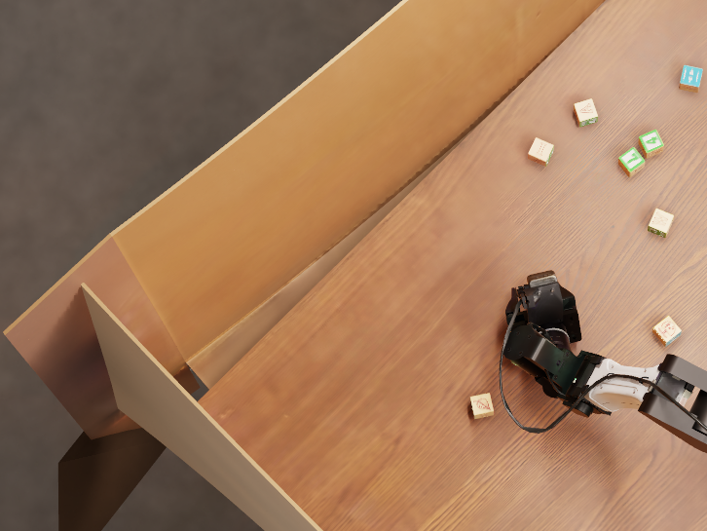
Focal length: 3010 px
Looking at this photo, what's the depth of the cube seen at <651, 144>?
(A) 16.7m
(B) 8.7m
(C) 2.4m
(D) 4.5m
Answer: (D)
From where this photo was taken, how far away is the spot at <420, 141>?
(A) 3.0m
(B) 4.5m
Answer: (B)
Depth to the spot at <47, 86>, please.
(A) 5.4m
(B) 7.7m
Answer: (A)
